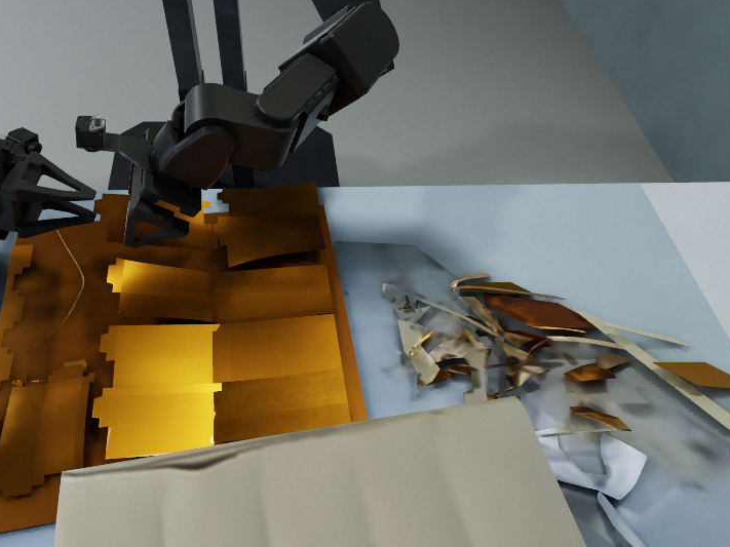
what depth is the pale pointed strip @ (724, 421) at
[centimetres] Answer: 74
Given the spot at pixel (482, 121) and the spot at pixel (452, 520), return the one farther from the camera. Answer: spot at pixel (482, 121)
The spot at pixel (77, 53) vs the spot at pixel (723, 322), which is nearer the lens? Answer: spot at pixel (723, 322)
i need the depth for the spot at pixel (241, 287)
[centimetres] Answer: 81
